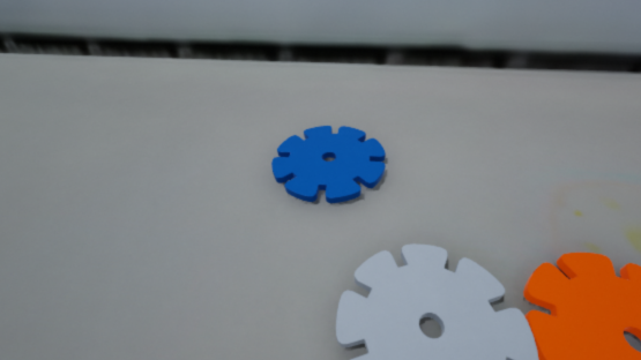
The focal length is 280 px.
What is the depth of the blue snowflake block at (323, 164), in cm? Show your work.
True span ≈ 3.2 cm
Endpoints: (271, 164), (384, 164)
Span in the image = 384 - 271 = 113 px
Distance = focal length · true span / span in the image = 280 · 3.2 / 113 = 7.9 cm
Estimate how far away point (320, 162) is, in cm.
8.2
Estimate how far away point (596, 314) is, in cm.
5.0
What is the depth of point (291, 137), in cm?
9.1
